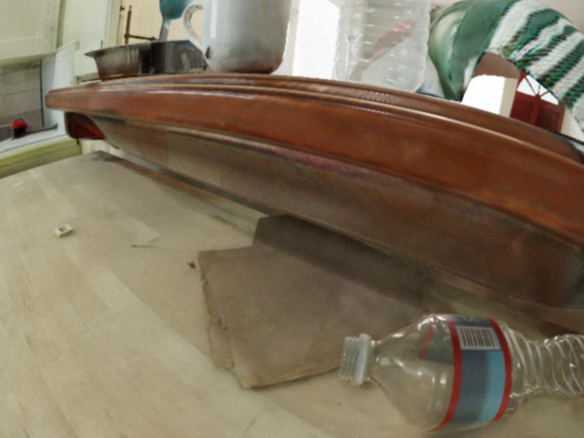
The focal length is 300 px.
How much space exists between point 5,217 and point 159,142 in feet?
0.92

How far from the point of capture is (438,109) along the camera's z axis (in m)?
0.12

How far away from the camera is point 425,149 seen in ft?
0.38

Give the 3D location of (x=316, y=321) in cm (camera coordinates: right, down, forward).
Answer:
(1.7, 7.1, 19.8)

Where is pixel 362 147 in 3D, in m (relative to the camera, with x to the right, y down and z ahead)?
(0.033, -0.033, 0.132)

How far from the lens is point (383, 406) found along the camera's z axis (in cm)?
14.0

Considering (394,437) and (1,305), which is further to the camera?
(1,305)

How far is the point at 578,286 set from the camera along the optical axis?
97mm

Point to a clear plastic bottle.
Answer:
(466, 373)

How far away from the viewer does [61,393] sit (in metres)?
0.11

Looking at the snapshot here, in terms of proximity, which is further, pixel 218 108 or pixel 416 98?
pixel 218 108

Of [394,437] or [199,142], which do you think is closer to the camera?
[394,437]

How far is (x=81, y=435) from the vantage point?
9.6cm

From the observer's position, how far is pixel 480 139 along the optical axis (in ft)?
0.33

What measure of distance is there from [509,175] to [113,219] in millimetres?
358

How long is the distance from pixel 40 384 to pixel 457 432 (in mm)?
245

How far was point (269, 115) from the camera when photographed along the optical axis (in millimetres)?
154

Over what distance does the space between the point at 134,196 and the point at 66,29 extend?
1.07 meters
